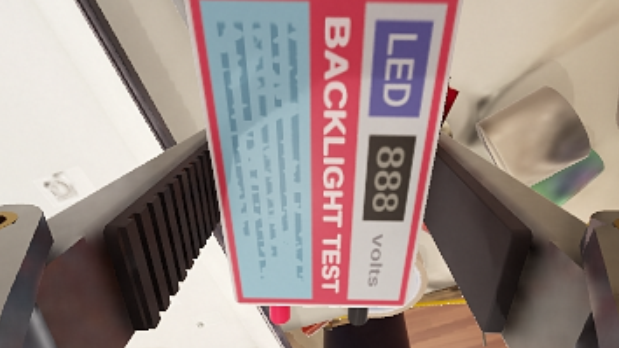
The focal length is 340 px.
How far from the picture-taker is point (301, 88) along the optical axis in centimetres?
7.9

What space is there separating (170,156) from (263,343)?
32.1 cm

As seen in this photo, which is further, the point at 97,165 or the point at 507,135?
the point at 97,165

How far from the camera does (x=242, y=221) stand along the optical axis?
0.310ft

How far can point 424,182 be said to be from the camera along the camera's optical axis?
0.087m

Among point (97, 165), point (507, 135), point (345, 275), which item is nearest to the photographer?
point (345, 275)

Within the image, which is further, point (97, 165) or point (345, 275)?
point (97, 165)

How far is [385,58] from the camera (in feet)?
0.247

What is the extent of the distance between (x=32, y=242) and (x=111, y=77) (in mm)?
219

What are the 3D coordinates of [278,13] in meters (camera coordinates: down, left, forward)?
(-0.032, 0.006, 0.073)

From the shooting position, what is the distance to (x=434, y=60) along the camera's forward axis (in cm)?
7.5

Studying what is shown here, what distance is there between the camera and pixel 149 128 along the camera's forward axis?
23.2 cm

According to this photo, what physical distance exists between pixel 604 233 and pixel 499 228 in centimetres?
1.5

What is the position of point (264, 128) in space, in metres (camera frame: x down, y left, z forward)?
(-0.010, 0.010, 0.083)

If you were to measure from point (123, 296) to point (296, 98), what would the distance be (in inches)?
2.05

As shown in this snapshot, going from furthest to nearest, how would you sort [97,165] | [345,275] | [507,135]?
[97,165], [507,135], [345,275]

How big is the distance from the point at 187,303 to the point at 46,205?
14.5 centimetres

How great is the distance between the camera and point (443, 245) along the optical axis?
7.5 cm

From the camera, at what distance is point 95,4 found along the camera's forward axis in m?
0.204

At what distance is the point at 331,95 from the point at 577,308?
0.196ft

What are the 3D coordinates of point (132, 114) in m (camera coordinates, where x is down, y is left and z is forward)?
(-0.037, 0.115, 0.235)

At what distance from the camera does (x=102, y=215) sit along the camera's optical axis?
0.052 meters
